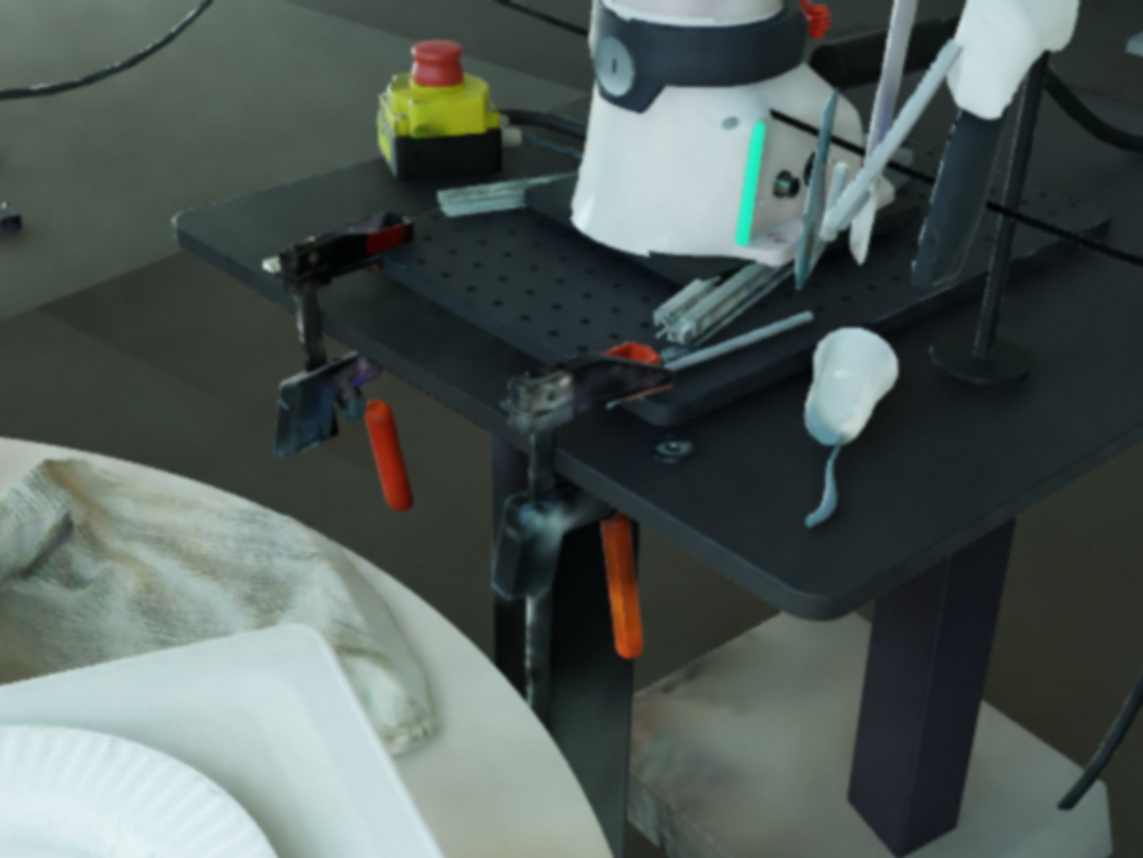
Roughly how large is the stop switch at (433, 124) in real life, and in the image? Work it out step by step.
Real size ≈ 9.4 cm
Edge pixels: (384, 159), (488, 87)
Size in pixels = √((488 − 384)² + (159 − 87)²) = 126 px
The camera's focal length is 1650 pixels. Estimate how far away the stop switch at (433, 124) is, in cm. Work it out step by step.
Depth = focal length × real size / size in pixels = 1650 × 9.4 / 126 = 123.1 cm
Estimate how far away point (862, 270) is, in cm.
105.3
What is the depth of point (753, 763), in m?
1.630
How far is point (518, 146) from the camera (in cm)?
127.4
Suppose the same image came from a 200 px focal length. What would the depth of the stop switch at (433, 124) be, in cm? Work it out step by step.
Depth = focal length × real size / size in pixels = 200 × 9.4 / 126 = 14.9 cm
